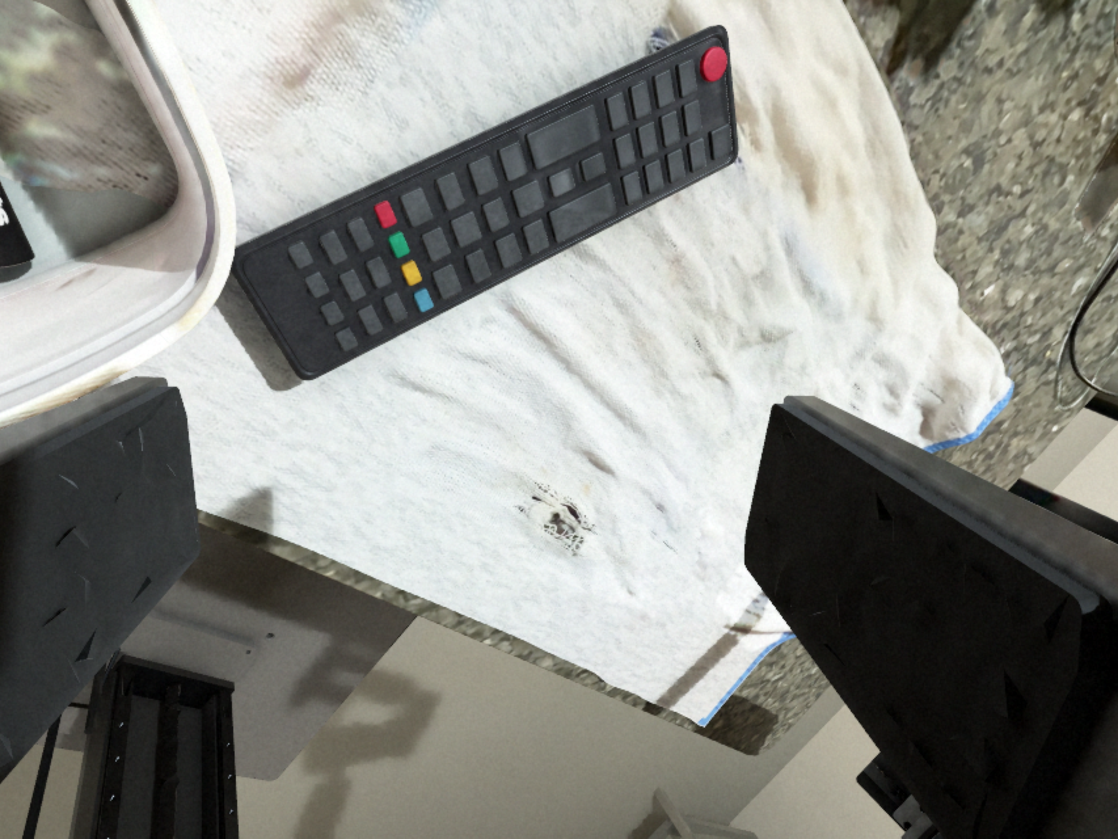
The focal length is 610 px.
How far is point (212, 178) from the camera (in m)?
0.103
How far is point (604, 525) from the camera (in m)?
0.295
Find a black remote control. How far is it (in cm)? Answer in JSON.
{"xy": [476, 211], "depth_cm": 18.3}
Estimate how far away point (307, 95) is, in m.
0.168
